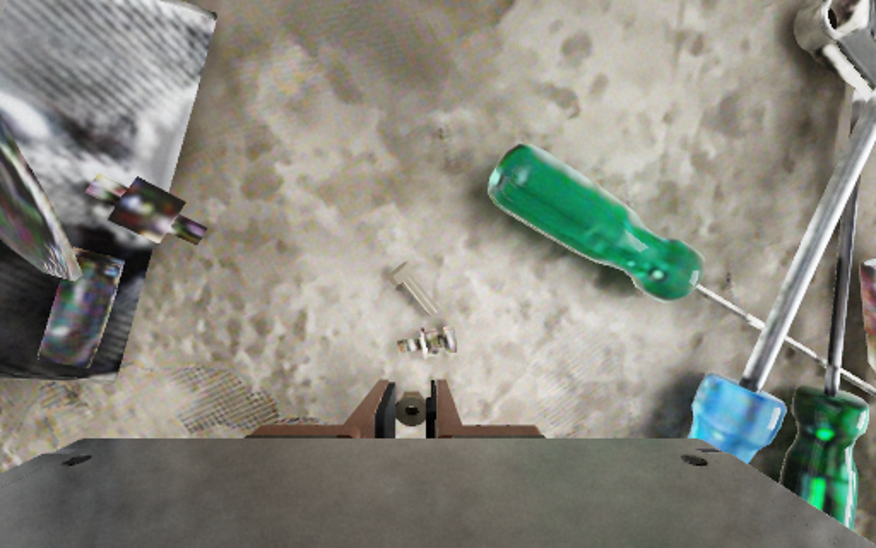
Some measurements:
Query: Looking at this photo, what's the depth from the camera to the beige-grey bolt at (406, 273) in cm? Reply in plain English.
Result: I'd say 16.5 centimeters.
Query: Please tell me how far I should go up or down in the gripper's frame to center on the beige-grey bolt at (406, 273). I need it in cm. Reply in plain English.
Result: About 5.8 centimeters up.
